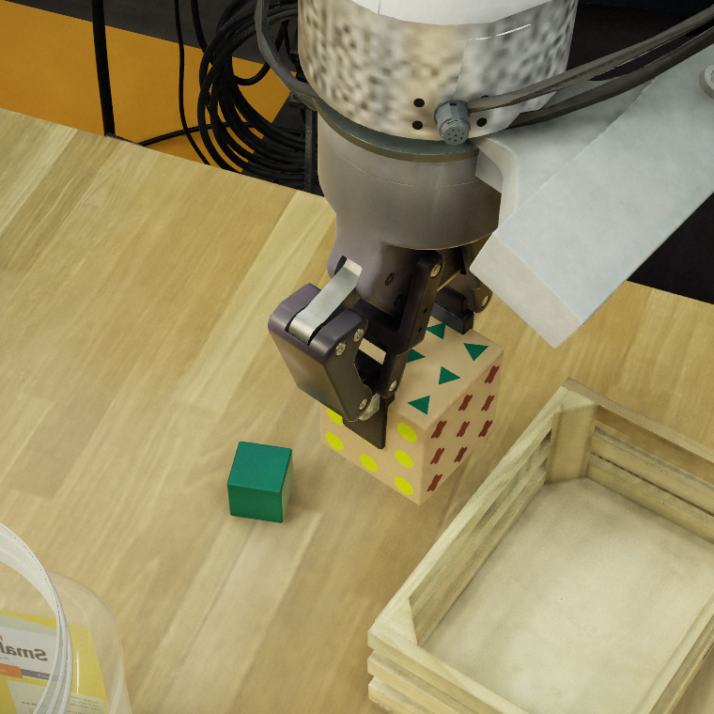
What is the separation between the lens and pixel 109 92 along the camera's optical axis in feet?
4.592

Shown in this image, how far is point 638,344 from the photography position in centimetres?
80.3

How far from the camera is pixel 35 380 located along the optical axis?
78.6 centimetres

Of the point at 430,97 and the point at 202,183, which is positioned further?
the point at 202,183

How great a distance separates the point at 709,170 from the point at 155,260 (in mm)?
407

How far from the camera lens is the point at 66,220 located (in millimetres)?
859

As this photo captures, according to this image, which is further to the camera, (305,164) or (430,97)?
(305,164)

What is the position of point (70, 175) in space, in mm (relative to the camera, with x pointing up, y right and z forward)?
(101, -159, 882)

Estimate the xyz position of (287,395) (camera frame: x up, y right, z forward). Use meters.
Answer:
(-0.019, -0.034, 0.780)

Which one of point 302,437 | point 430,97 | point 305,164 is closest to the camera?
point 430,97

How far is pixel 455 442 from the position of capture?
648 mm

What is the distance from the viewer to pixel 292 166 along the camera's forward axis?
43.32 inches

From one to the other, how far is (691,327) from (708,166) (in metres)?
0.324

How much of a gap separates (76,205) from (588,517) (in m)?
0.333

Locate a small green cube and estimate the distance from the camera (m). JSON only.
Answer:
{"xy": [263, 497], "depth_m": 0.716}

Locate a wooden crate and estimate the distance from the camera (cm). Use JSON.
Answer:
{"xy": [569, 546], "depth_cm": 72.0}

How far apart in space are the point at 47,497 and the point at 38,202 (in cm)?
19.9

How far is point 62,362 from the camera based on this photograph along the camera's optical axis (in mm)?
794

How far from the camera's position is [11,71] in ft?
6.730
